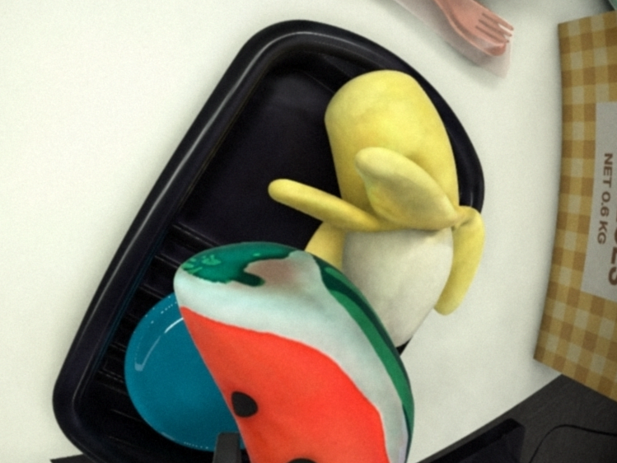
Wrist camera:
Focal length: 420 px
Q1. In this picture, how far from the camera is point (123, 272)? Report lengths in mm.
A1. 160 mm.

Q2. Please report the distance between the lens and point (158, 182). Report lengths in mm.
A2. 162 mm.

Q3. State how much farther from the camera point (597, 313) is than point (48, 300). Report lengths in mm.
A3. 77 mm.

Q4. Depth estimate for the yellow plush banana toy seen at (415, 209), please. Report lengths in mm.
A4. 152 mm.

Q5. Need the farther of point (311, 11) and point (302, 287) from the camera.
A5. Point (311, 11).

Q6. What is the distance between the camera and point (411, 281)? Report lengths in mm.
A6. 168 mm.

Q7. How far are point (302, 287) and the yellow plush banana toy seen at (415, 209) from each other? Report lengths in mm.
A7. 80 mm.

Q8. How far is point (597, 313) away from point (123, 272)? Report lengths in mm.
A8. 306 mm.

